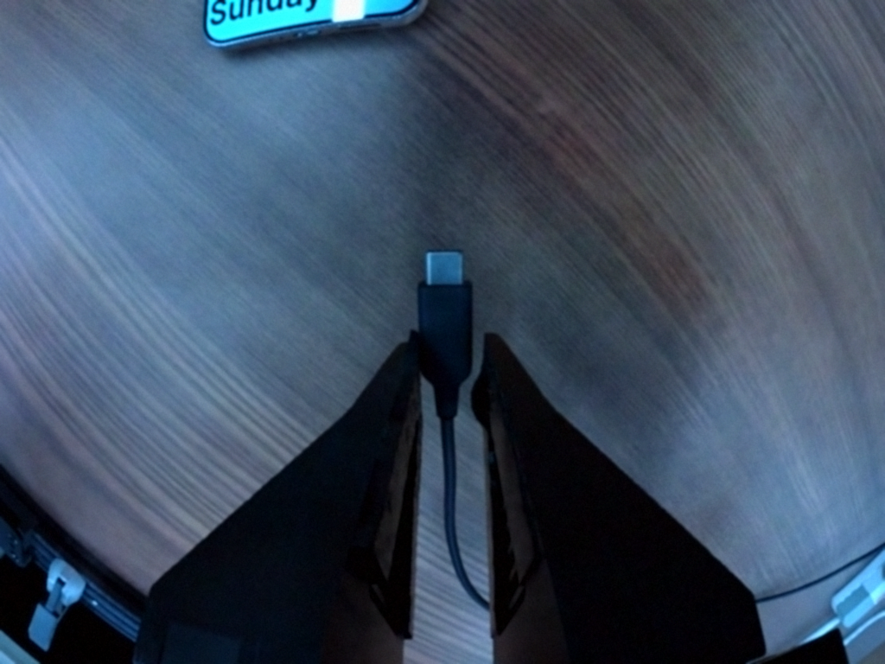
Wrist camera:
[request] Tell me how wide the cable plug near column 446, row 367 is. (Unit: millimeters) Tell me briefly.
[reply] 12mm or so.
